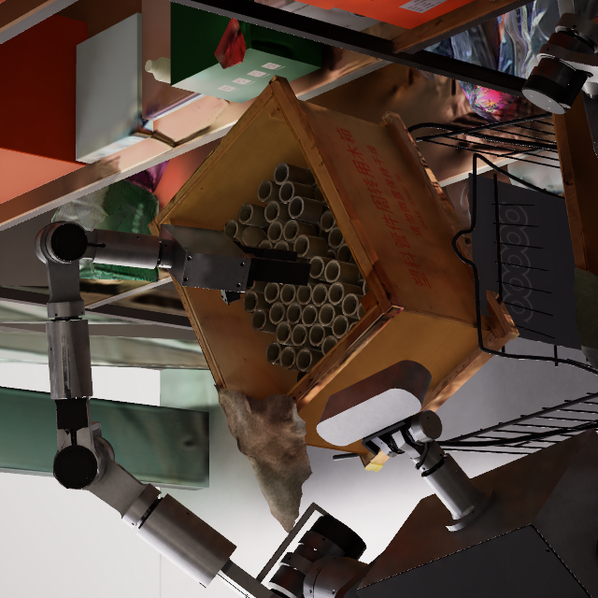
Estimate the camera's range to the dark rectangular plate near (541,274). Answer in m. 2.82
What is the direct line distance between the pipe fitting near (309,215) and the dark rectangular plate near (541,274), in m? 0.33
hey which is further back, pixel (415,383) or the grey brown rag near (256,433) grey brown rag near (256,433)
